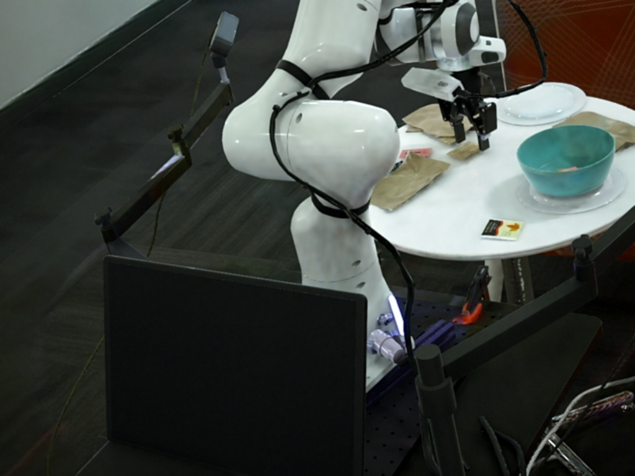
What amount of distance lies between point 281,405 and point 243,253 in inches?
92.74

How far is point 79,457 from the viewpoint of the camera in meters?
2.891

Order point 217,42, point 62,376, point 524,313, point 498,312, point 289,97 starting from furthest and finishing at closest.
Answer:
1. point 62,376
2. point 217,42
3. point 498,312
4. point 289,97
5. point 524,313

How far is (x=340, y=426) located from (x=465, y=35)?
3.199ft

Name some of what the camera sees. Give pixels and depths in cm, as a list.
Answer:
- teal bowl (563, 142): 207.4 cm
- brown sugar packet (462, 152): 221.0 cm
- brown crumpled paper (392, 191): 215.3 cm

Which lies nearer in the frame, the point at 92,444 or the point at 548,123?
the point at 548,123

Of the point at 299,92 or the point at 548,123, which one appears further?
the point at 548,123

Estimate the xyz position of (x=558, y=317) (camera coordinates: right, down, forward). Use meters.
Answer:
(0.279, 0.092, 1.314)

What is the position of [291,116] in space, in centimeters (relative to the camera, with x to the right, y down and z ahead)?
(-3.4, -15.9, 147.9)

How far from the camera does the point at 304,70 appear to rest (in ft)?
4.931

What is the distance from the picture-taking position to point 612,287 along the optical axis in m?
3.009

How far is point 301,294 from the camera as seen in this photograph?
3.988 feet

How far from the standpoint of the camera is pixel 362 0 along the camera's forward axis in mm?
1512

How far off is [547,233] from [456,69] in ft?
1.242

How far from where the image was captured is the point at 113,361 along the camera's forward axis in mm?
1384

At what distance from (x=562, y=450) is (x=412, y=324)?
84.6 centimetres

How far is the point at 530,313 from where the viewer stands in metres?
1.292

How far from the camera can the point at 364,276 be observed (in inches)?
62.14
